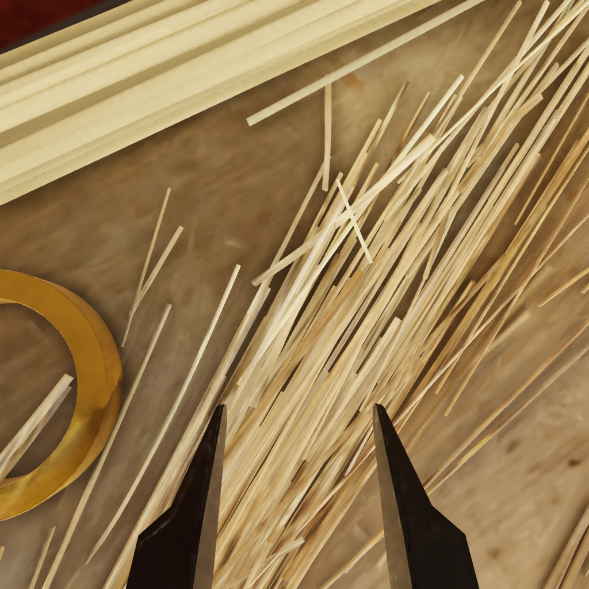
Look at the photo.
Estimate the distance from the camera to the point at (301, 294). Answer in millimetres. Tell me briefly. I'd estimate 187 millimeters.
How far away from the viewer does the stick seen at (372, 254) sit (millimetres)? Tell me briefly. Depth: 198 millimeters.
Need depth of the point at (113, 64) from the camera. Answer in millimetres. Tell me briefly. It's roughly 172 millimeters from the lens.
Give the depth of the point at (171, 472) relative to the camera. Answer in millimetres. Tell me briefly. It's 193 millimeters away.
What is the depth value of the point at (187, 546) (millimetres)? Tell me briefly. That's 82 millimeters.
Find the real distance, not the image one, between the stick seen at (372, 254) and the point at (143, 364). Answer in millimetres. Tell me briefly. Around 116 millimeters, point to point.
